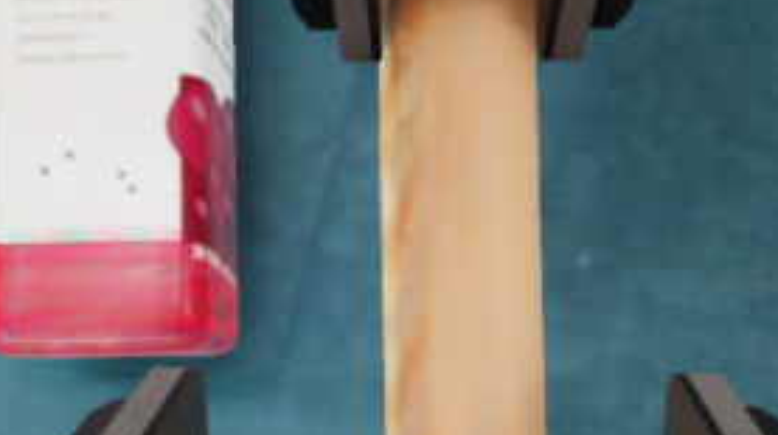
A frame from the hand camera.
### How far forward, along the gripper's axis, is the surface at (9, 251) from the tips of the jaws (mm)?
102

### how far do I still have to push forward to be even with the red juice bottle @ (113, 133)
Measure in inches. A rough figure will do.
4

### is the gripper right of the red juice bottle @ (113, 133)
Yes

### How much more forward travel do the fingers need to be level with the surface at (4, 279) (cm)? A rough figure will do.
10

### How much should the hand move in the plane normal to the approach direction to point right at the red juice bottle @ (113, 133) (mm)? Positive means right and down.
(-81, -27)

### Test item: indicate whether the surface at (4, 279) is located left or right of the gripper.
left

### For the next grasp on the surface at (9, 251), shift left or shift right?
left

